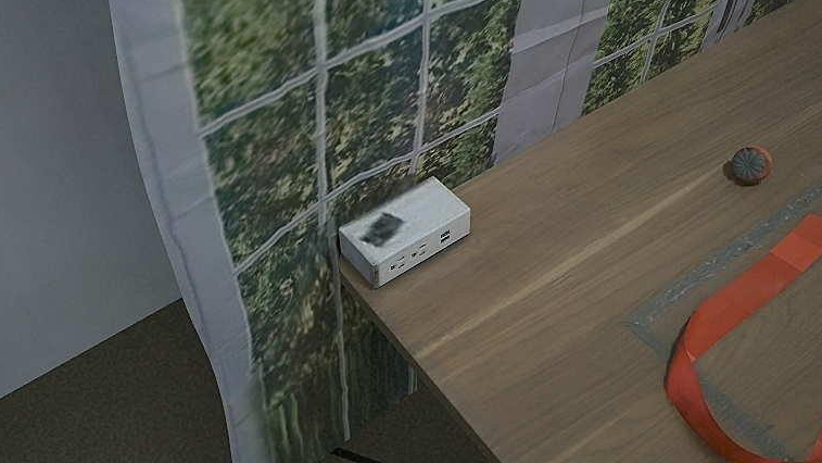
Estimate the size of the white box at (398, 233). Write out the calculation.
Real size ≈ 14.8 cm
Endpoints: (351, 262), (459, 198)
Apparent size = √((459 - 351)² + (262 - 198)²) = 126 px
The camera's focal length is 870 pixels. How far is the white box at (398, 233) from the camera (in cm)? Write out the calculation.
Distance = focal length · real size / apparent size = 870 · 14.8 / 126 = 102.2 cm
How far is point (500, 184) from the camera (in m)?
1.108
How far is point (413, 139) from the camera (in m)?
1.006
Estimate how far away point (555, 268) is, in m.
1.007
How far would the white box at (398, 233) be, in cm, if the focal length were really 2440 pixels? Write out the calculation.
Distance = focal length · real size / apparent size = 2440 · 14.8 / 126 = 286.6 cm
